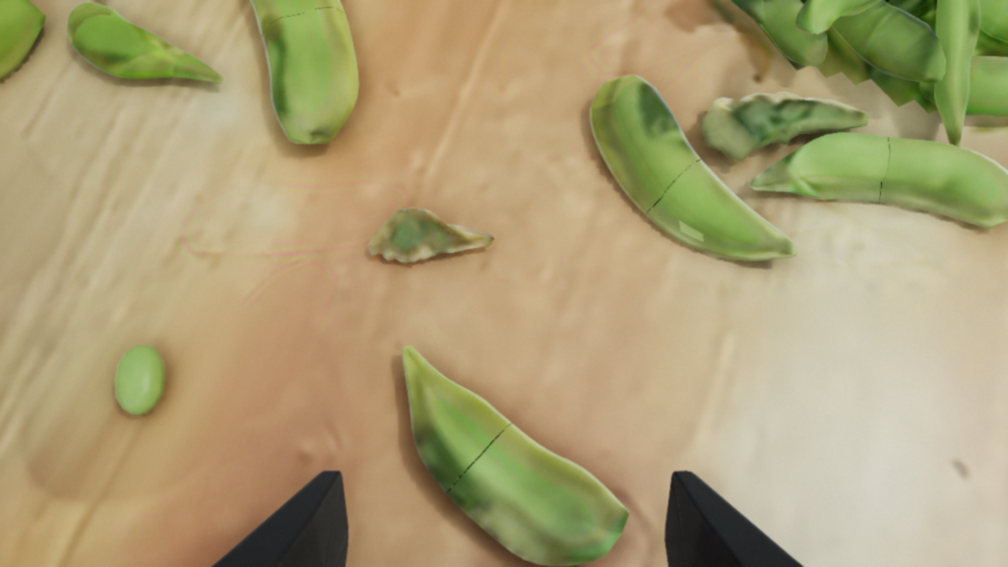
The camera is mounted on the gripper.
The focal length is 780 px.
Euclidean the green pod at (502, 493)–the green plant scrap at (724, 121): 96 mm
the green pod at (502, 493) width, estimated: 20 mm
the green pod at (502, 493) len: 29 mm
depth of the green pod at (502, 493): 142 mm
